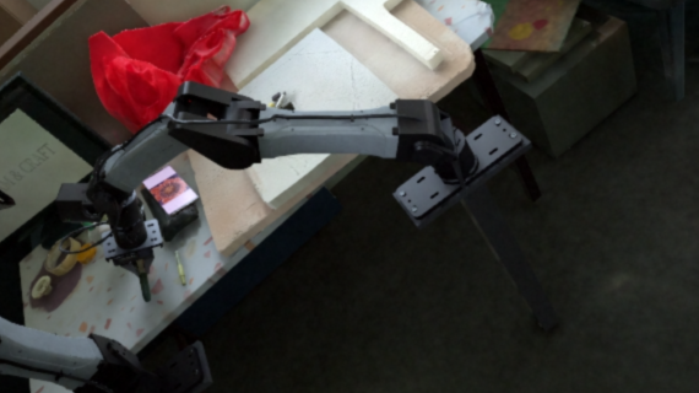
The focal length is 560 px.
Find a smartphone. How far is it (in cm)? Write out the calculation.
Position in the image: (172, 199)
Edge pixels: (157, 201), (182, 180)
Apparent span = √((182 − 157)² + (201 − 180)²) = 33 px
Actual span ≈ 6.9 cm
Depth = focal length × actual span ÷ apparent span = 560 × 6.9 ÷ 33 = 117.1 cm
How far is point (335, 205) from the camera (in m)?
1.798
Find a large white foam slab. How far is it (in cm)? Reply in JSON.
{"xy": [278, 32], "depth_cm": 127.8}
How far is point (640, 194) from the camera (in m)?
1.361
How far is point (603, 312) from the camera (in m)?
1.257
